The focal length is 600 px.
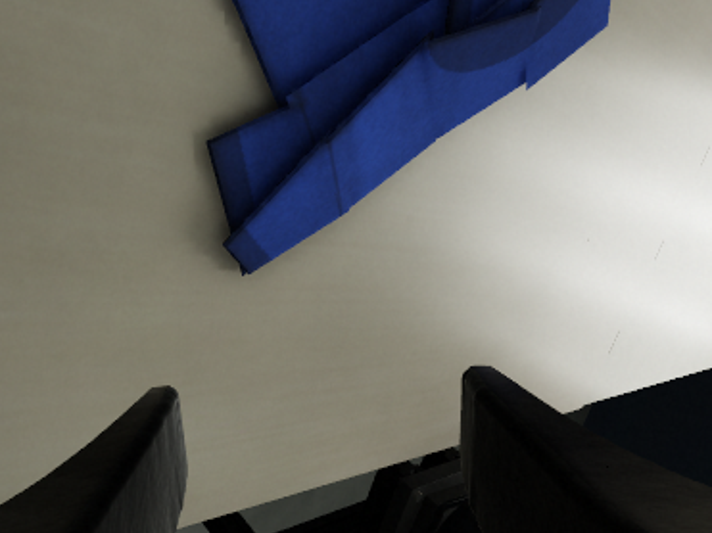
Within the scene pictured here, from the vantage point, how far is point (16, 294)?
9.71 inches

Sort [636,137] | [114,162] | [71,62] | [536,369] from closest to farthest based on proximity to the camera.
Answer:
[71,62] < [114,162] < [636,137] < [536,369]

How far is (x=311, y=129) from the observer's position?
0.302 meters

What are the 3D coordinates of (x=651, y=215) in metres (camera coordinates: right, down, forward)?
(0.337, -0.058, 0.712)

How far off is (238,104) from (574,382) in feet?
2.069

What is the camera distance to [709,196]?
82.6 centimetres

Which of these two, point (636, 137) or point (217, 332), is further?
point (636, 137)

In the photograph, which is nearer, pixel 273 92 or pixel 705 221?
pixel 273 92

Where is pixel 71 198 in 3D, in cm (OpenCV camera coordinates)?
(-12.0, -2.9, 24.7)

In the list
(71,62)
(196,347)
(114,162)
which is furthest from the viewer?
(196,347)

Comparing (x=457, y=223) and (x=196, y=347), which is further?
(x=457, y=223)

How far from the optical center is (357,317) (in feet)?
1.361

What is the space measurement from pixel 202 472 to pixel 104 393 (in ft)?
0.338

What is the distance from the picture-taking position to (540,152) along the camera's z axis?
48.8cm

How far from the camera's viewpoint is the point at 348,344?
420 mm

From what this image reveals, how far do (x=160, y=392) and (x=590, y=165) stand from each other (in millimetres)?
522

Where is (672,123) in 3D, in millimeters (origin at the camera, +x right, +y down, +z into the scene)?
(326, -148, 643)

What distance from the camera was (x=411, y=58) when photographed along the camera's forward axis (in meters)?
0.310

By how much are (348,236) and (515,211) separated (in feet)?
0.610

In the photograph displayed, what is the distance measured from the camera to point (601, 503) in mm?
73

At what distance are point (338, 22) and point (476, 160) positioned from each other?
0.564 ft

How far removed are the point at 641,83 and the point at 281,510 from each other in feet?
5.316

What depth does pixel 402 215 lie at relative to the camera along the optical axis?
0.402 metres
